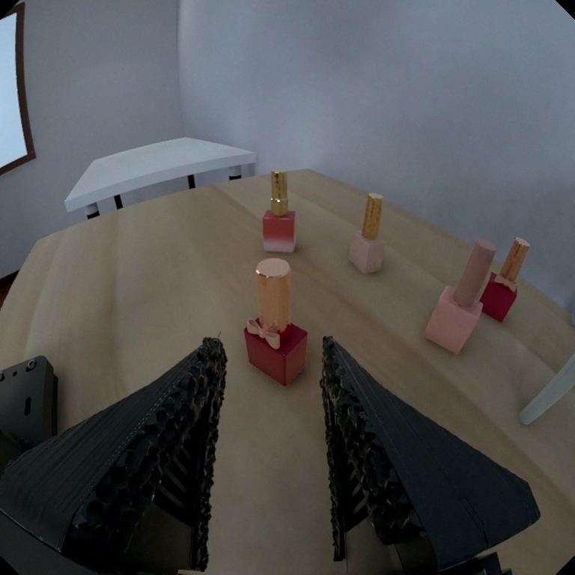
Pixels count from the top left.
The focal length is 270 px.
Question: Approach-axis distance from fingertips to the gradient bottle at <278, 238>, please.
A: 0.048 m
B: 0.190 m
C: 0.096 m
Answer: B

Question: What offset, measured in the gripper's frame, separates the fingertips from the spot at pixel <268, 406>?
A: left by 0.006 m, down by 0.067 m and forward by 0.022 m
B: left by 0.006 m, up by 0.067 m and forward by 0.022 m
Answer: A

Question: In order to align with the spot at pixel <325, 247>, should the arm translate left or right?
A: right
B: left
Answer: A

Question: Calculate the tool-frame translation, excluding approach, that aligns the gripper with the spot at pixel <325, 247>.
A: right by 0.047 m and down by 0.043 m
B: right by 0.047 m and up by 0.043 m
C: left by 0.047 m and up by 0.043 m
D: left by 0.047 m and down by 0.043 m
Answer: A

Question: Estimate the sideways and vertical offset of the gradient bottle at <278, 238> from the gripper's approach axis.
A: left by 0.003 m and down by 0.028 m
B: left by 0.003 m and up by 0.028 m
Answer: A

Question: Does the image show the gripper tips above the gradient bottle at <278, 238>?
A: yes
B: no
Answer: B

